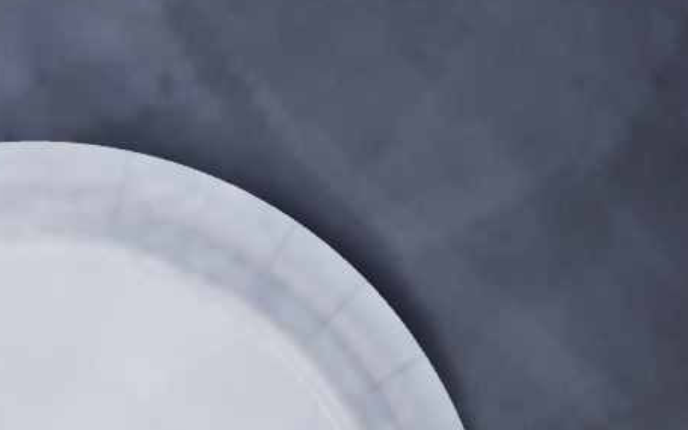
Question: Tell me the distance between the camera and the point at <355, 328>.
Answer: around 783 mm

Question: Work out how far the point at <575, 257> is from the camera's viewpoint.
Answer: around 779 mm

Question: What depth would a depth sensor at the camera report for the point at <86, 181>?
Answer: around 781 mm

